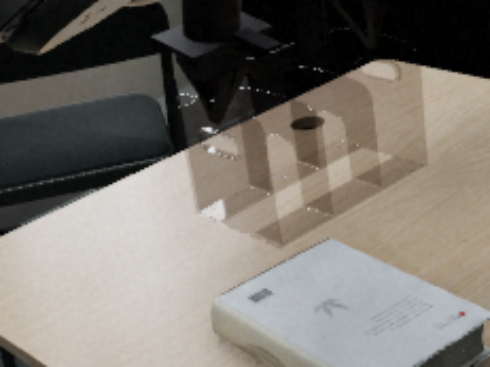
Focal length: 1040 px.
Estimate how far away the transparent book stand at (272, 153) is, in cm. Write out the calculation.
Real size ≈ 28.3 cm
Edges: (191, 188), (421, 90)
Size in pixels = √((421 - 191)² + (188 - 90)²) = 250 px
Distance from the camera = focal length × real size / size in pixels = 1040 × 28.3 / 250 = 117.7 cm
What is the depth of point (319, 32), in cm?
263.4
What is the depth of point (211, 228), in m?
1.177
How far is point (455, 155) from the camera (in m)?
1.266
